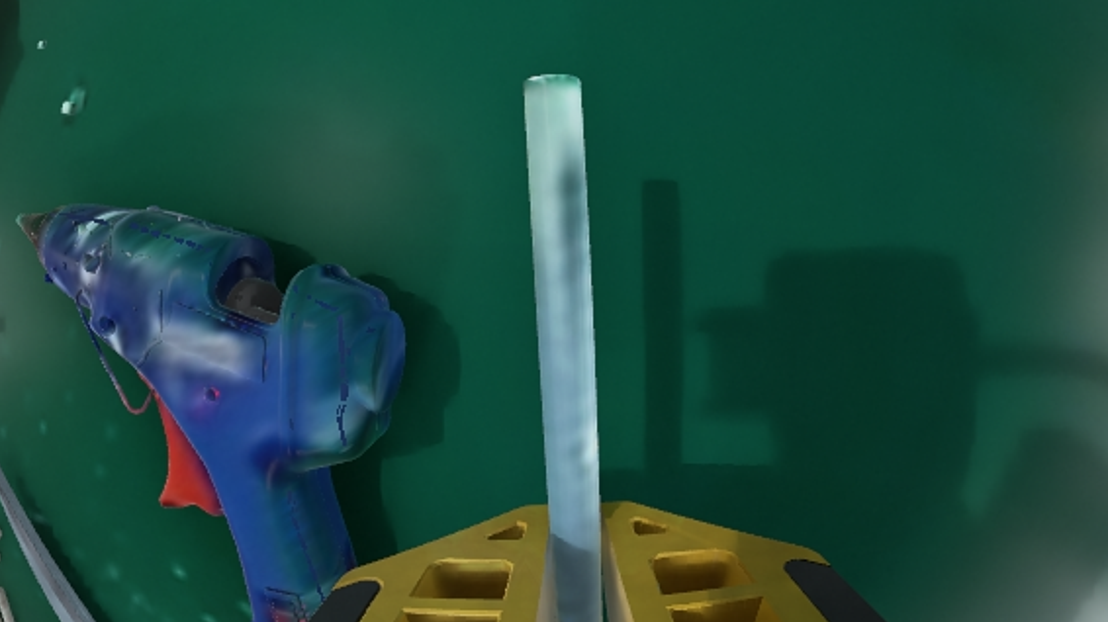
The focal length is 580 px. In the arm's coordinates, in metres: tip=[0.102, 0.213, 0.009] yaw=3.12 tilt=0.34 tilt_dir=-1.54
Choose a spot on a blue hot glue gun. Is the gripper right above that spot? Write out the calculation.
Blue hot glue gun: at (194, 329)
Where the gripper would land: (573, 463)
Gap right in the image ≈ -0.069 m
Gap up in the image ≈ 0.037 m
Image right, in the arm's axes = (cos(yaw), sin(yaw)) = (cos(3.12), sin(3.12)) = (-1.000, 0.022)
Image up, in the arm's axes = (-sin(yaw), cos(yaw)) = (-0.022, -1.000)
Move = gap right × image right + gap up × image up = -0.069 × (-1.000, 0.022) + 0.037 × (-0.022, -1.000) = (0.068, -0.039) m
Target = tip + move = (0.102, 0.213) + (0.068, -0.039) = (0.170, 0.174) m
Length of the move = √(0.068² + (-0.039)²) = 0.078 m
Lined up (within 0.02 m)? 0.078 ≥ 0.02, so no
